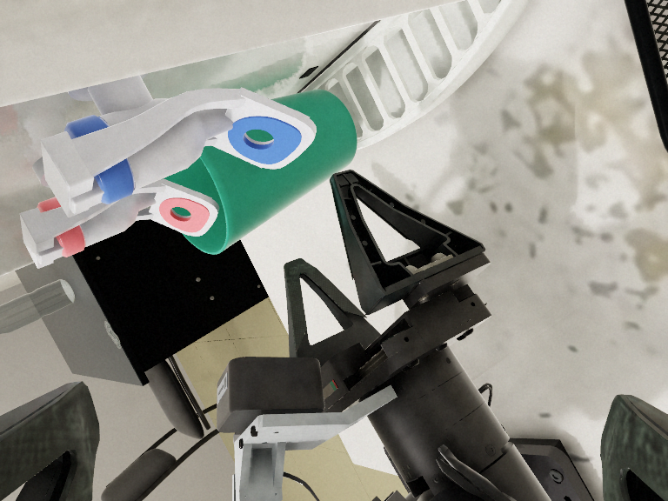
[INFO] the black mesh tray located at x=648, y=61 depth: 197 mm.
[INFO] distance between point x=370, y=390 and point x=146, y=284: 1163 mm.
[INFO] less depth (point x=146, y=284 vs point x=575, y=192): Point x=575, y=192.
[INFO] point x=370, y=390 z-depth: 252 mm.
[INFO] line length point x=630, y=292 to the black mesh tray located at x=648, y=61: 131 mm.
